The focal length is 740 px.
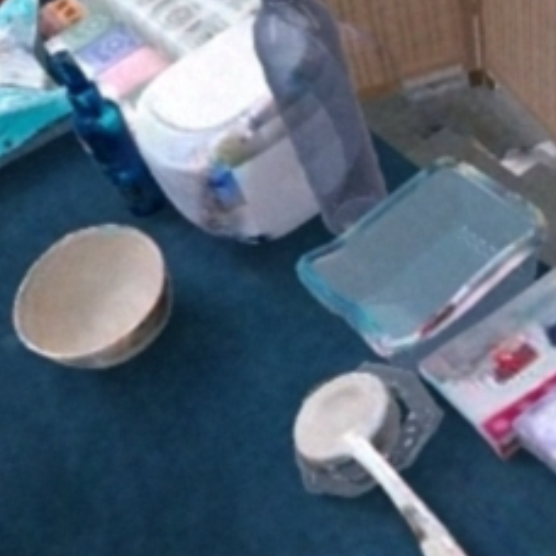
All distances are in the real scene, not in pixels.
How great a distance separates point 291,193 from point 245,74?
0.296 feet

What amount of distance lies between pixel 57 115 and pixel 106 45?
0.303 feet

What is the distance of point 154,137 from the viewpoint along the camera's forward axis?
0.569m

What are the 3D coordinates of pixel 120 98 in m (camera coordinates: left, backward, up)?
(0.140, -0.746, 0.161)

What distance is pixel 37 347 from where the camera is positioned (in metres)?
0.569

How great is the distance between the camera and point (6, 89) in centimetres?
79.0

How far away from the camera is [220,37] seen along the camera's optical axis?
61.2 cm

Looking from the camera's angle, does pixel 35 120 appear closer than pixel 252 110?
No

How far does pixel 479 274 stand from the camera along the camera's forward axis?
1.523 feet

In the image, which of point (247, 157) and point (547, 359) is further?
point (247, 157)

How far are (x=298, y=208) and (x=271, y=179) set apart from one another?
0.046 metres

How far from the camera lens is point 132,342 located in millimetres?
556

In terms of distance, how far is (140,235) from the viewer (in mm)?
600

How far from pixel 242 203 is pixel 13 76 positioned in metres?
0.362

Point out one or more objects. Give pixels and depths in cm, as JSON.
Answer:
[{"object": "white long handled utensil", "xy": [362, 452], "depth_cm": 43.7}, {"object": "round bowl", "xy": [74, 310], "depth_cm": 62.3}]

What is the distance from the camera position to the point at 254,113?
54.6 cm

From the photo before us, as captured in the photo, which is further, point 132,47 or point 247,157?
point 132,47

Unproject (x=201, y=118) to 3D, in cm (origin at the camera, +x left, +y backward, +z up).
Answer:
(5.1, -55.8, 11.0)
